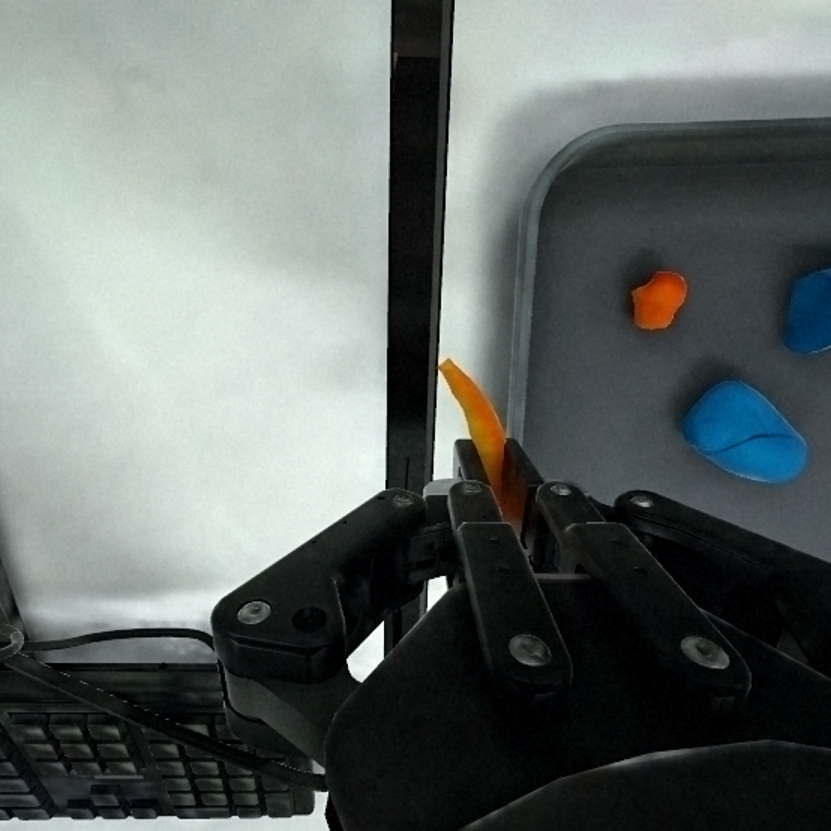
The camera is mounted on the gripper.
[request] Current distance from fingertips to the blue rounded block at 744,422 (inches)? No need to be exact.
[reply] about 5 inches
